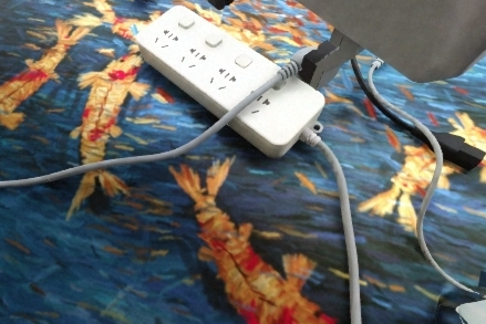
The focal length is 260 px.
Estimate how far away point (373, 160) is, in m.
0.243
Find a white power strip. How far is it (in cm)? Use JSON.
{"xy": [233, 63], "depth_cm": 26.3}
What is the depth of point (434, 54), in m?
0.081
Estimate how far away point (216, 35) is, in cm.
27.4
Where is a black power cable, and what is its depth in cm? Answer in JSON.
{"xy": [383, 110], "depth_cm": 25.4}
